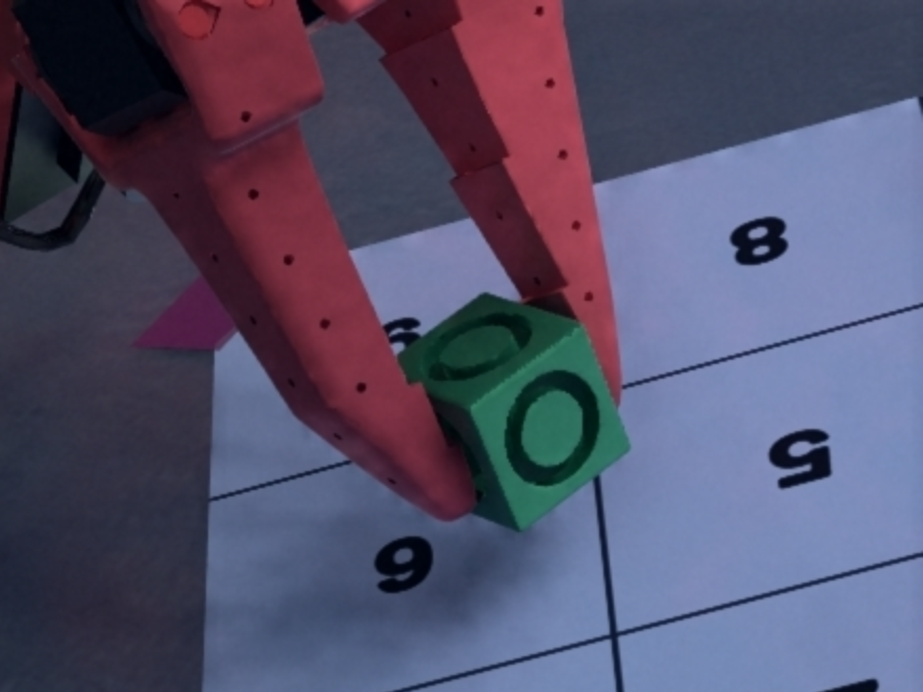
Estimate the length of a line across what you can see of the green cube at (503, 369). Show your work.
True size ≈ 3.2 cm
Edges: (469, 300), (566, 498)
Apparent size = √((566 - 469)² + (498 - 300)²) = 220 px
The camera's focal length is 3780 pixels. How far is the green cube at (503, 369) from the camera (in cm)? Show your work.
Distance from the camera = focal length · true size / apparent size = 3780 · 3.2 / 220 = 55.0 cm
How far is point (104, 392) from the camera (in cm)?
61.3
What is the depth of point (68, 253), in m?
0.653
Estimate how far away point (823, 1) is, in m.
0.642
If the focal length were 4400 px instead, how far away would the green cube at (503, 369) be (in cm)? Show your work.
Distance from the camera = focal length · true size / apparent size = 4400 · 3.2 / 220 = 64.0 cm
